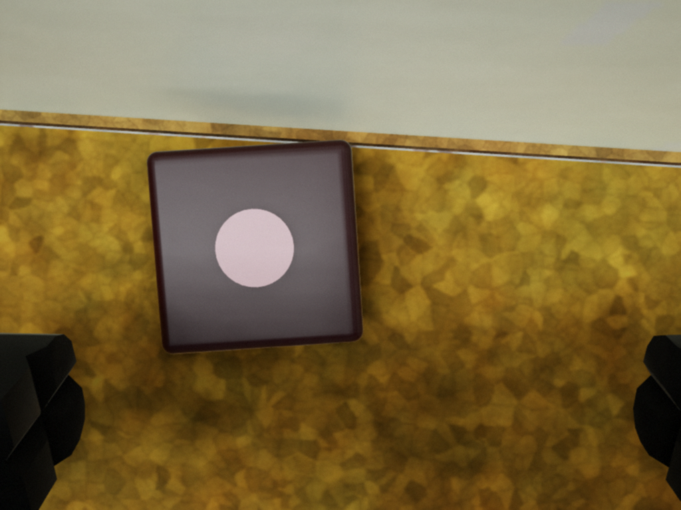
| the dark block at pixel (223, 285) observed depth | 10.4 centimetres |
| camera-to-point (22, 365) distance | 7.2 centimetres |
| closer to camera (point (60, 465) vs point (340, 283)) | point (340, 283) |
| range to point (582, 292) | 14.1 centimetres |
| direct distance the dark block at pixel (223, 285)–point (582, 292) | 8.7 centimetres |
